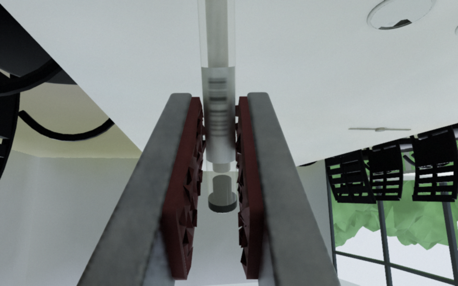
jaw tip to the oval disc at x=409, y=7 distance (cm) = 34
